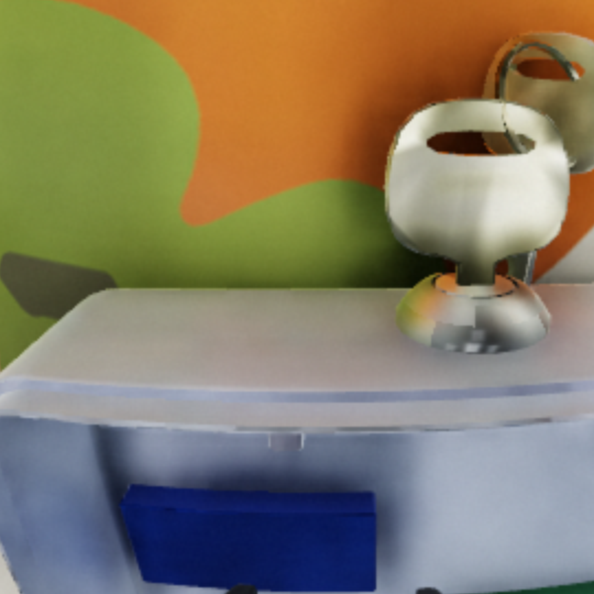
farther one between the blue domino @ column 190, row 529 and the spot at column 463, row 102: the blue domino @ column 190, row 529
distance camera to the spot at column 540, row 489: 9.7 centimetres
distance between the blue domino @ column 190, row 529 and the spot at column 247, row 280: 4.5 centimetres
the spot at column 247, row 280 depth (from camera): 9.2 centimetres
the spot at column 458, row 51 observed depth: 7.7 centimetres
